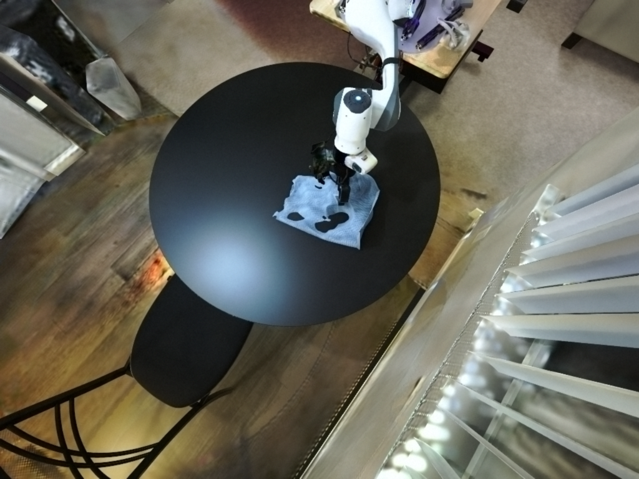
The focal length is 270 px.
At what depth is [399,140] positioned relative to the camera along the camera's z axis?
1.031m

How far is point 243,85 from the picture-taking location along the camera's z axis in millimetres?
1125

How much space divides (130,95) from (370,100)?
1.986m

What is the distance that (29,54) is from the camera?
1.406 metres

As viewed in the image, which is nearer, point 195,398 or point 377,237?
point 377,237

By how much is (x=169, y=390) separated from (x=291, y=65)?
1419 millimetres

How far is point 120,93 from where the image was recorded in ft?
5.820

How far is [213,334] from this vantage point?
3.692 feet

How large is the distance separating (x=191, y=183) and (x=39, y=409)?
33.98 inches

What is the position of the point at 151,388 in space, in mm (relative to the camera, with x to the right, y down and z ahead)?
(-667, 592, 1075)

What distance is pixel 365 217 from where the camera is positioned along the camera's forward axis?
0.944 metres

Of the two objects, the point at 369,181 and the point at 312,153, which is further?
the point at 369,181

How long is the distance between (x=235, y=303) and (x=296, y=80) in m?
0.920

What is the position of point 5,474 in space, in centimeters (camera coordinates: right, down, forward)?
(-82.8, 62.1, 71.3)

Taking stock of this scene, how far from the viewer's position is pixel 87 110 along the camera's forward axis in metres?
1.780

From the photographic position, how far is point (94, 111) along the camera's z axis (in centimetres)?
182.4

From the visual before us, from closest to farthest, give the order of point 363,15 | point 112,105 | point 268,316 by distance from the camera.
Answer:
1. point 363,15
2. point 268,316
3. point 112,105
